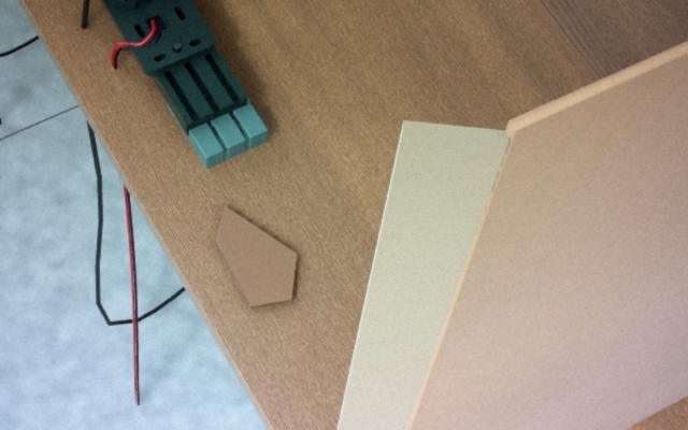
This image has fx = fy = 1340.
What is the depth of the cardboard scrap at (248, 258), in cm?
117.3
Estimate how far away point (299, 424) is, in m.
1.07
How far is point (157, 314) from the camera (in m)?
1.91
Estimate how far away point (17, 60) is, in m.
2.09
